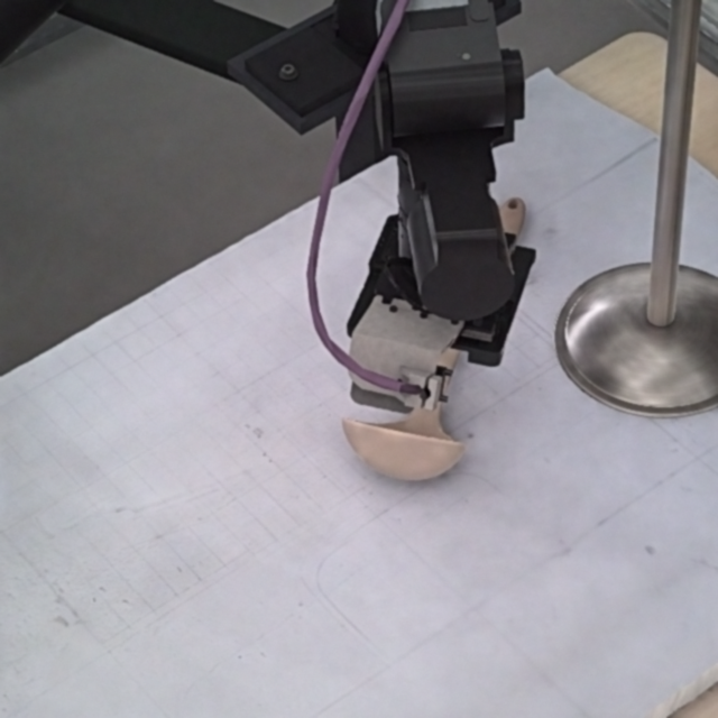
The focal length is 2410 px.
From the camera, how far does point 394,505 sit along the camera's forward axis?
1.610 metres

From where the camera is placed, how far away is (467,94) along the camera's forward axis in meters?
1.406

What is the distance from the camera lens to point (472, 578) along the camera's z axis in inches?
61.69

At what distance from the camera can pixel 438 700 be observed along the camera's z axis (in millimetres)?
1504

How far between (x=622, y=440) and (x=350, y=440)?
0.622 ft

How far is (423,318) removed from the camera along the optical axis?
1515 mm

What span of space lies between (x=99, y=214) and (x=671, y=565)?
1318 mm

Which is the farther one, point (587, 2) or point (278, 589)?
point (587, 2)

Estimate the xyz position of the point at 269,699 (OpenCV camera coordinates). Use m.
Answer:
(-0.056, 0.213, 1.509)

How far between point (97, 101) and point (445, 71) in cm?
153.0

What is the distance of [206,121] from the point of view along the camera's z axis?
9.354 feet

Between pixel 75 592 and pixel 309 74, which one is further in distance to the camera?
pixel 309 74

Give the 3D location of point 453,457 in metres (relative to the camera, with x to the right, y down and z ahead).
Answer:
(0.062, 0.065, 1.586)

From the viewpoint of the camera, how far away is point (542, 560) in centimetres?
157.5

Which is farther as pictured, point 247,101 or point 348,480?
point 247,101

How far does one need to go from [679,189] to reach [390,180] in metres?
0.306

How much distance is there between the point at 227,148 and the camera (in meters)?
2.818

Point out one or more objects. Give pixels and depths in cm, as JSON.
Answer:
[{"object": "steel utensil stand", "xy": [647, 319], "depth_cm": 168.4}, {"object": "beige ladle", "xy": [397, 451], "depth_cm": 158.1}]
